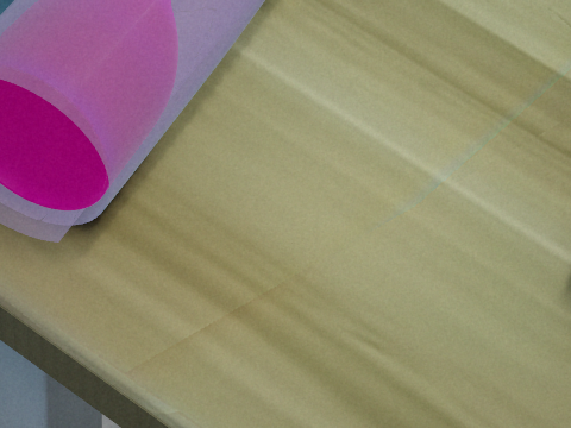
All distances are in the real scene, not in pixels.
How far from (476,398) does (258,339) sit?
0.10 meters

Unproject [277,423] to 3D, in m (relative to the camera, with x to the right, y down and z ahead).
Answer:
(-0.003, 0.089, 1.305)

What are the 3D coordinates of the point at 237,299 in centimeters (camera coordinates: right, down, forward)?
(-2.1, 3.8, 135.0)

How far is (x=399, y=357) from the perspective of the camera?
133.2 cm

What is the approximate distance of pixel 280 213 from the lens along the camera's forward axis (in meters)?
1.39

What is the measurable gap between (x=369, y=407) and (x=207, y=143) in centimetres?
16.9

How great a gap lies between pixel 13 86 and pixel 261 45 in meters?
0.13

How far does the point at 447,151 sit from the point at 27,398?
0.771 ft

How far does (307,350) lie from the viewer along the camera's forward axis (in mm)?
1332

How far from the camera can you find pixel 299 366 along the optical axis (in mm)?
1326

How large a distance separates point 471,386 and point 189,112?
0.20 m

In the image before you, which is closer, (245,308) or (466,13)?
(245,308)

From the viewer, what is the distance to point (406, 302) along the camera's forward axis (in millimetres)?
1353

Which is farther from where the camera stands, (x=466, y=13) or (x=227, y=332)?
(x=466, y=13)

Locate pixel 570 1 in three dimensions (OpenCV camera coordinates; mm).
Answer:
(138, -103, 1484)

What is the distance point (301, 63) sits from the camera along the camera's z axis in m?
1.45

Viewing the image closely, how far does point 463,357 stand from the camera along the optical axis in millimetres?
1333

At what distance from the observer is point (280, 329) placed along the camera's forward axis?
1.34 meters

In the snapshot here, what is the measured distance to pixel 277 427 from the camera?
1.30 metres

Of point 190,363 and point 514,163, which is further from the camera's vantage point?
point 514,163

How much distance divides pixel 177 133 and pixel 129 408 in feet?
0.52
